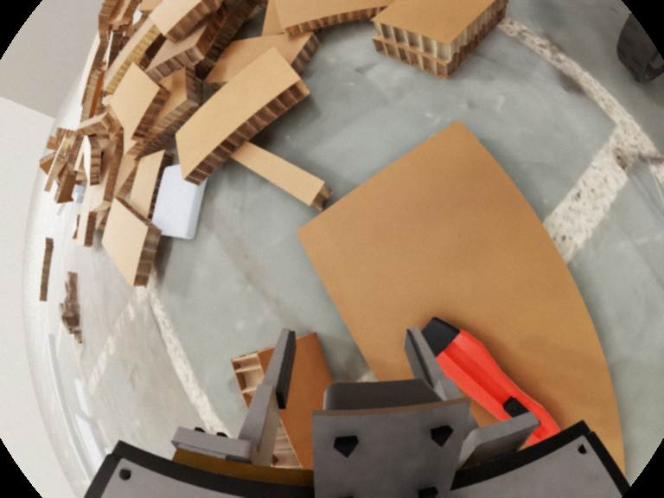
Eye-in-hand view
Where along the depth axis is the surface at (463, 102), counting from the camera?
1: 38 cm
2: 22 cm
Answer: 2
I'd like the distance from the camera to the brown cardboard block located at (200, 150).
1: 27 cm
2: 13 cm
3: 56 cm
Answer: 1
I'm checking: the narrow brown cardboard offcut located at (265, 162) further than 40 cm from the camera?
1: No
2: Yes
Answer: 1
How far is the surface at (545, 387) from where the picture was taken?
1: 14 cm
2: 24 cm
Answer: 1
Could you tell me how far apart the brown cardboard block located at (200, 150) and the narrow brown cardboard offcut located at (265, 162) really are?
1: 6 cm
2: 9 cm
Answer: 2
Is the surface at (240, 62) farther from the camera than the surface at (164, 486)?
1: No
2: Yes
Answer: 2
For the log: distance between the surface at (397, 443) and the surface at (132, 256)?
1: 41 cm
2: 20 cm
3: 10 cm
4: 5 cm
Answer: 1
